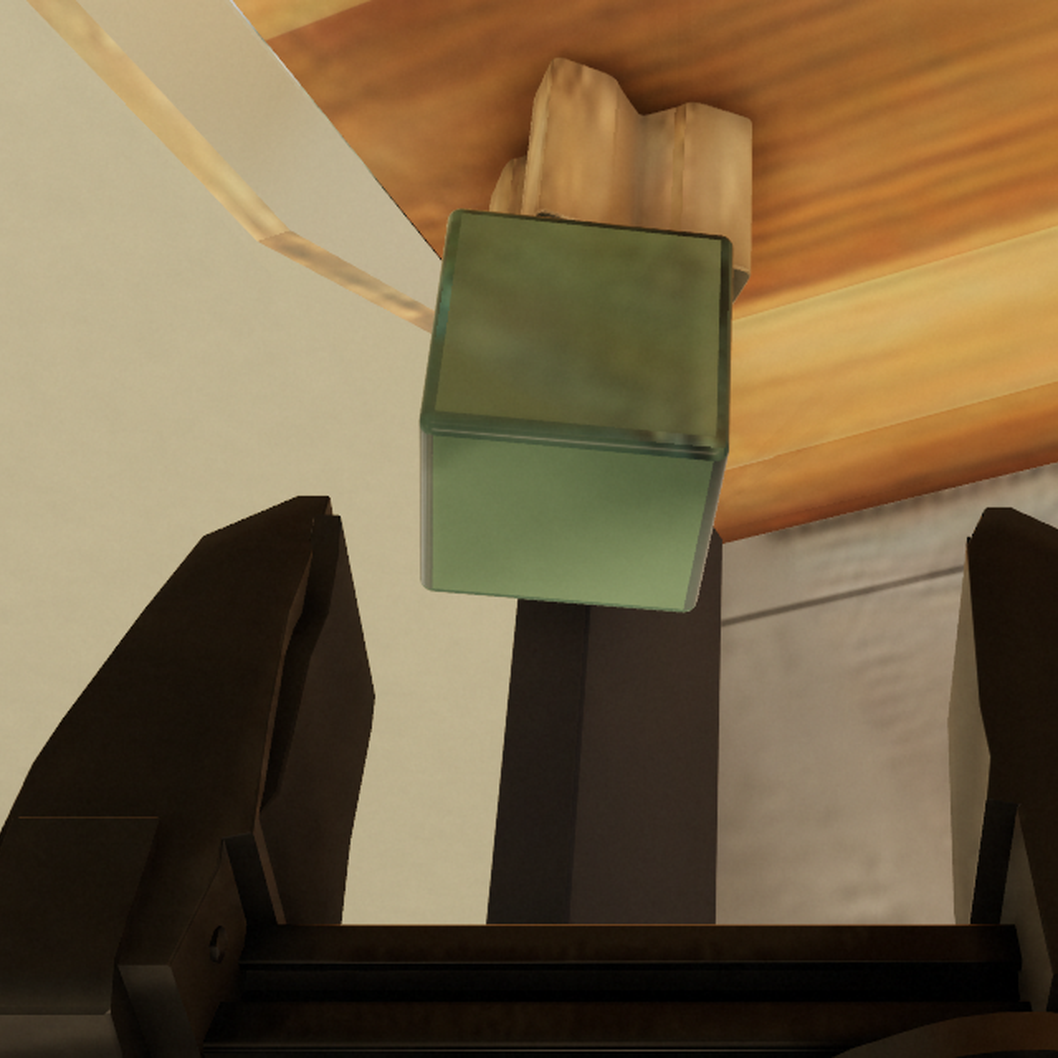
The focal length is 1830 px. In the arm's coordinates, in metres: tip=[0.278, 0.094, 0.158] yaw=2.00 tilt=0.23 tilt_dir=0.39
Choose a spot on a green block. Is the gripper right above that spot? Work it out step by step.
Green block: pixel (625, 470)
Going straight down, the gripper lands at: (682, 37)
Error right in the image ≈ -0.004 m
Error up in the image ≈ -0.008 m
Image right, in the arm's axes = (cos(yaw), sin(yaw)) = (cos(2.00), sin(2.00)) = (-0.416, 0.909)
Image up, in the arm's axes = (-sin(yaw), cos(yaw)) = (-0.909, -0.416)
Move = error right × image right + error up × image up = -0.004 × (-0.416, 0.909) + (-0.008) × (-0.909, -0.416) = (0.009, 0.000) m
New position = tip + move = (0.278, 0.094) + (0.009, 0.000) = (0.287, 0.094) m
Distance to move = √(0.009² + 0.000²) = 0.009 m
Lined up (within 0.02 m)? 0.009 < 0.02, so yes
